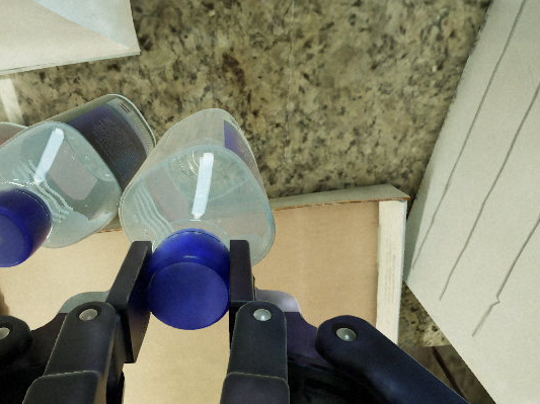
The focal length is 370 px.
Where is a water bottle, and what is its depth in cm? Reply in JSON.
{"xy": [200, 180], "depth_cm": 14.6}
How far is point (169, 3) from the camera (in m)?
0.274
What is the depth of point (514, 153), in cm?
23.5
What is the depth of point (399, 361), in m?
0.074
